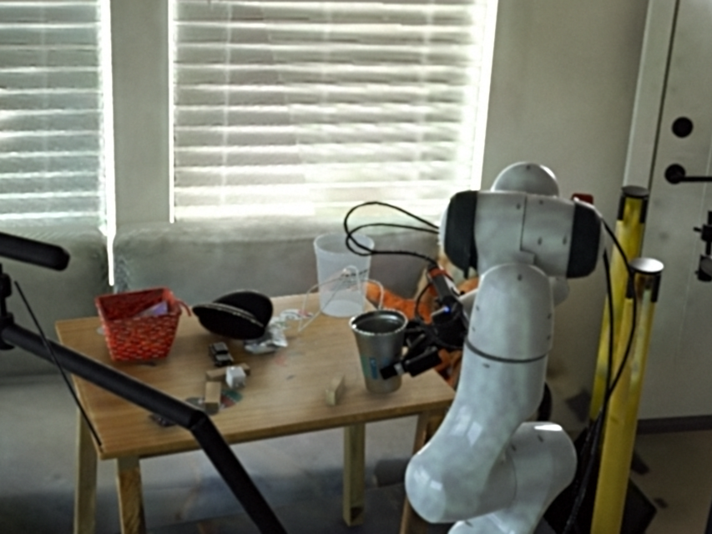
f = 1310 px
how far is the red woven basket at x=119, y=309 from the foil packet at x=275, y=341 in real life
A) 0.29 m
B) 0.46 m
A) 0.29 m

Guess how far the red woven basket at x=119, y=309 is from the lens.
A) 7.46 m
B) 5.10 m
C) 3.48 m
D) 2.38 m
D) 2.38 m

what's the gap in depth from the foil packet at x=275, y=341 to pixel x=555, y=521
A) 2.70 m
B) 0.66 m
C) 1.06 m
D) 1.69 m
C) 1.06 m

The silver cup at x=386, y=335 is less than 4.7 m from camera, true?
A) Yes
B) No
A) Yes

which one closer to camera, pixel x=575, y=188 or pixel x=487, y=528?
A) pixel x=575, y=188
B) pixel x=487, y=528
B) pixel x=487, y=528

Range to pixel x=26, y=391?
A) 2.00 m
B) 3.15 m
B) 3.15 m

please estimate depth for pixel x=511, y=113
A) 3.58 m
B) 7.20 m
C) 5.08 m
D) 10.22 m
A) 3.58 m

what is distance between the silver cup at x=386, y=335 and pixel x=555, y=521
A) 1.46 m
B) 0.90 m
A) 1.46 m

